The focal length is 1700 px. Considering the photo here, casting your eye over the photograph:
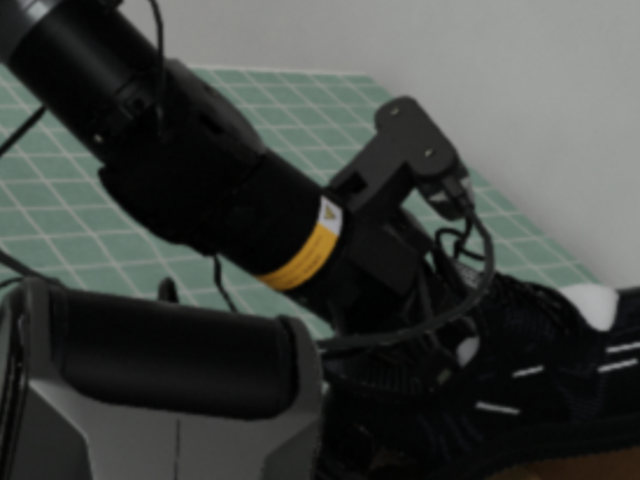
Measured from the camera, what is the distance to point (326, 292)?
85.7cm

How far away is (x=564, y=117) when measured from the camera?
1.658 metres

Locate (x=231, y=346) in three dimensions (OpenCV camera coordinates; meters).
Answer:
(-0.027, 0.033, 0.529)

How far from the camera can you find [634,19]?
5.146ft

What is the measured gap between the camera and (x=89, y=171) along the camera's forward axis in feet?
4.973

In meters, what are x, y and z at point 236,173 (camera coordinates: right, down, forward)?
(-0.039, -0.031, 0.803)

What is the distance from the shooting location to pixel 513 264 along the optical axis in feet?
5.137

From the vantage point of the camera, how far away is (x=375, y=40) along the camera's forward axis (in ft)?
6.386

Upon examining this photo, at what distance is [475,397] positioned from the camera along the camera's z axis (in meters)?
0.918

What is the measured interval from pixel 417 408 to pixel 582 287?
130mm

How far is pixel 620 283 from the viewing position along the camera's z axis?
158.9 cm

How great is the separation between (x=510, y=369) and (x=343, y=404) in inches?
3.79

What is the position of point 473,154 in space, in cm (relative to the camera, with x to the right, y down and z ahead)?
(16.1, -9.0, 178.7)

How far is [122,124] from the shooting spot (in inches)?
31.07
